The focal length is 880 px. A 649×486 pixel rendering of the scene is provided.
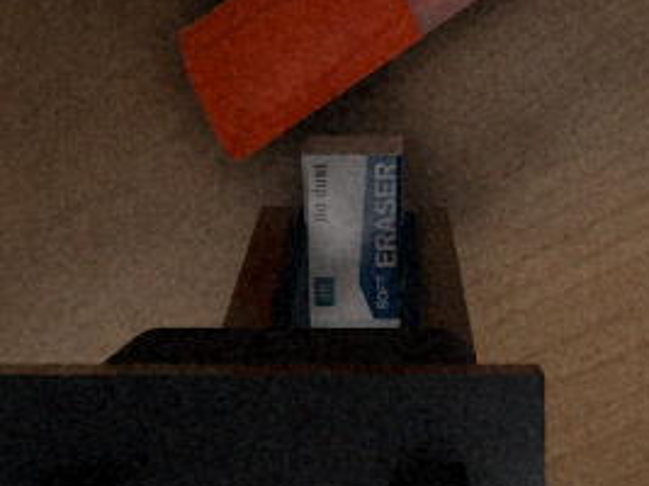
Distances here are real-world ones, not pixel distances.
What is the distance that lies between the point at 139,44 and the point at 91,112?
0.017 m

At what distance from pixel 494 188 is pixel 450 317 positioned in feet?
0.162

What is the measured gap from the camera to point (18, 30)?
0.163 metres

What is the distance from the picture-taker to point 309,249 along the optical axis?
0.153m

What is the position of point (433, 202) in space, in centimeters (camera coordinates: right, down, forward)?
(2.2, -0.8, 17.2)

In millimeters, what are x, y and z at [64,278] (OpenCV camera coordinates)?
(-52, 6, 183)

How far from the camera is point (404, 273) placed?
141 mm

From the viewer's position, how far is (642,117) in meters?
0.162

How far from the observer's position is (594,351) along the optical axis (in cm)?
18.3

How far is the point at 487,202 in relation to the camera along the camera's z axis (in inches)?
6.74

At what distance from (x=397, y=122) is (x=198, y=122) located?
3.8 centimetres

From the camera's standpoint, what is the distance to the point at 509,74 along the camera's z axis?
16.0 centimetres

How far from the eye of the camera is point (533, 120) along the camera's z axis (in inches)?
6.45

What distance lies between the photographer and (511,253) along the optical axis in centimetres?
17.5

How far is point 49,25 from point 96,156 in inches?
1.04

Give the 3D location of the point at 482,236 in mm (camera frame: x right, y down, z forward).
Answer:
(31, -1, 174)

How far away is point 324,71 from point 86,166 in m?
0.054
